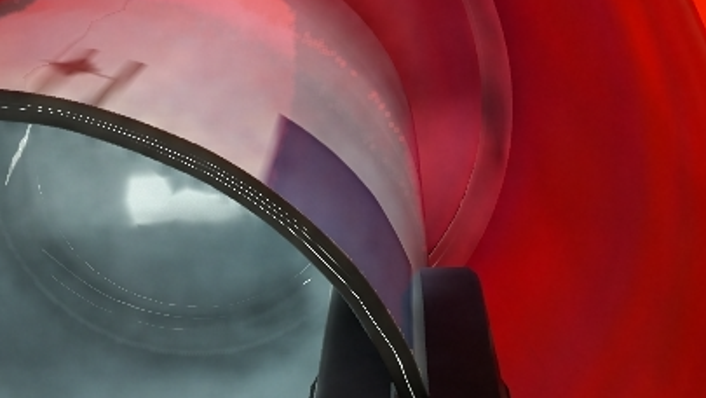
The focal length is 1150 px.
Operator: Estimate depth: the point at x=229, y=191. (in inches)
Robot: 3.4
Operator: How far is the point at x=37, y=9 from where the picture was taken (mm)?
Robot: 115
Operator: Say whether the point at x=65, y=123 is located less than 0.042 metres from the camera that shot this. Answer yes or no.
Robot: no
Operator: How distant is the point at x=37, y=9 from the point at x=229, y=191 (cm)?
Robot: 3.9
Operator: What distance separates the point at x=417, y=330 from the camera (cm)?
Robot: 10.0
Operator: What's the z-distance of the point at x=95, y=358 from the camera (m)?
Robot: 0.180
